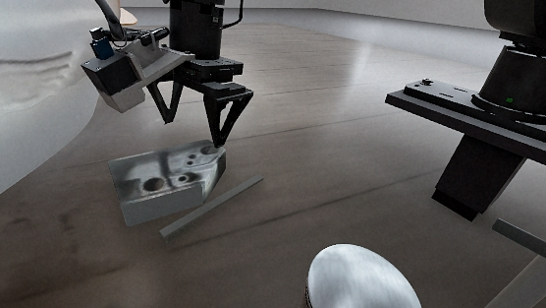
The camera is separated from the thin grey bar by 29.7 cm.
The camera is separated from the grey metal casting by 27.4 cm.
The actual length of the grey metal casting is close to 13.3 cm.
